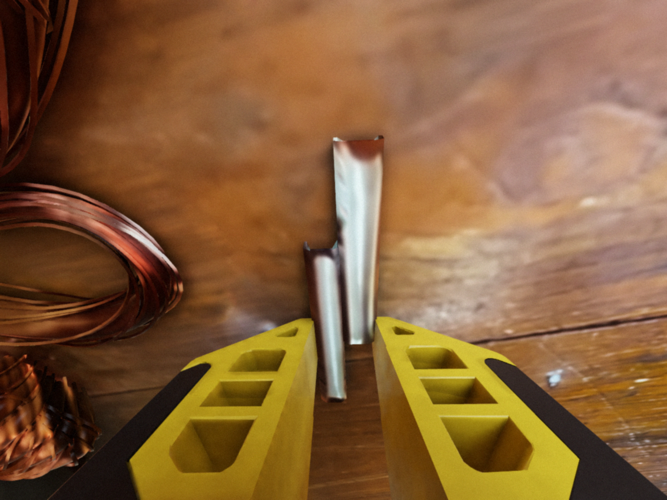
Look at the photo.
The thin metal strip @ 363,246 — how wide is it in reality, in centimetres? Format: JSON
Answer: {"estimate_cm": 1.1}
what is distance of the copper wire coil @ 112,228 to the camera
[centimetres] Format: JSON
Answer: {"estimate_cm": 6.7}
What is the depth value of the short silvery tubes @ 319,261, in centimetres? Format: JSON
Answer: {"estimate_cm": 7.5}
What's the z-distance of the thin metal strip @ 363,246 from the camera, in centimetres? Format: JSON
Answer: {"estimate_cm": 7.3}
